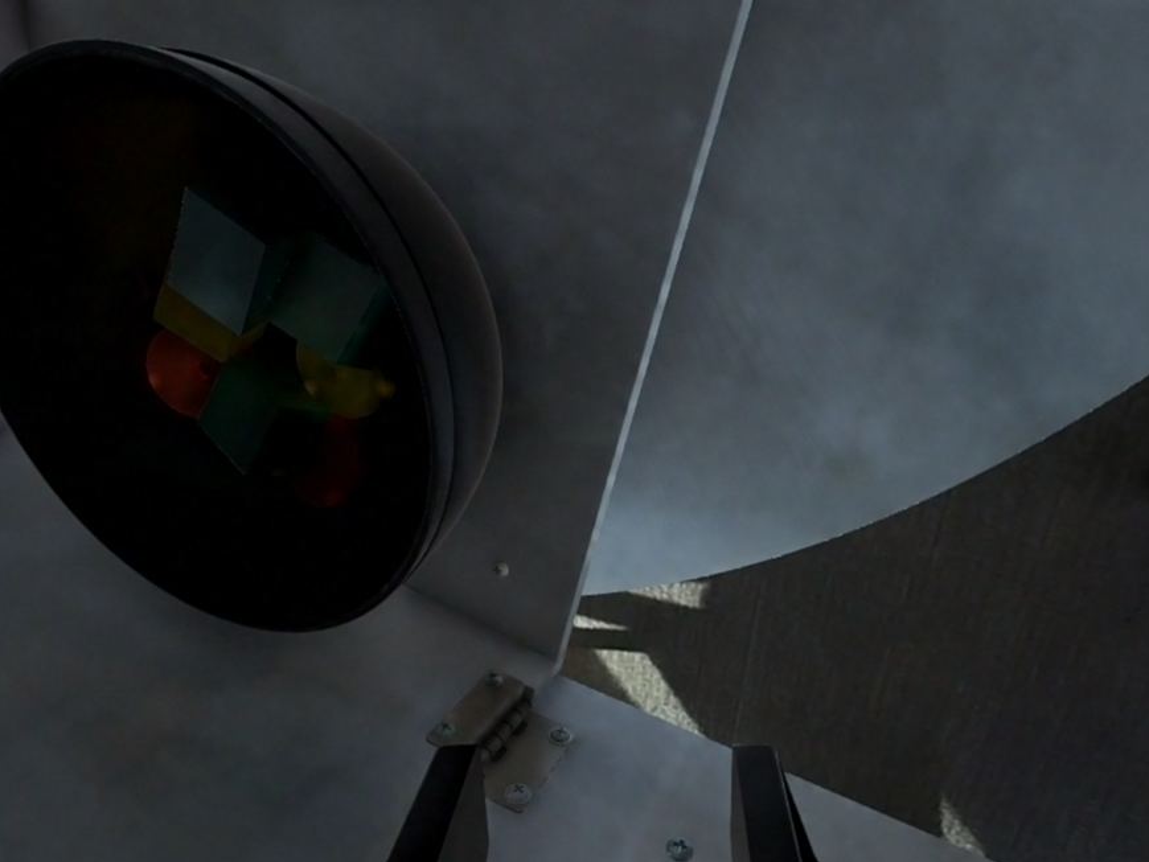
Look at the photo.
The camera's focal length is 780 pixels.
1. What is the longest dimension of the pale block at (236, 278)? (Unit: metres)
0.046
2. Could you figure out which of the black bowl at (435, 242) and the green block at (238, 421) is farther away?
green block
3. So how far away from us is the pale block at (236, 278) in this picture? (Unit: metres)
0.231
